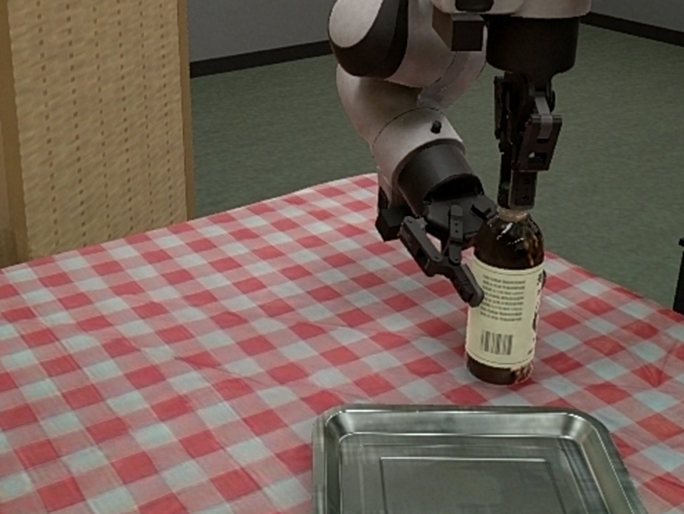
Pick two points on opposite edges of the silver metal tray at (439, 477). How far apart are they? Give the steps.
Actual span ≈ 25.4 cm
Edges: (311, 481), (635, 486)
Span in the image = √((635 - 311)² + (486 - 481)²) = 324 px
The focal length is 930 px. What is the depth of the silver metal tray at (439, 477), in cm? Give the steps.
Depth = focal length · actual span / span in the image = 930 · 25.4 / 324 = 72.9 cm
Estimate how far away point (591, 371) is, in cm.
91.4
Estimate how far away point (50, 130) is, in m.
1.28
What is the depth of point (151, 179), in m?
1.58
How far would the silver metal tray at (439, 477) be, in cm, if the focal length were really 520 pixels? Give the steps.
Depth = focal length · actual span / span in the image = 520 · 25.4 / 324 = 40.8 cm
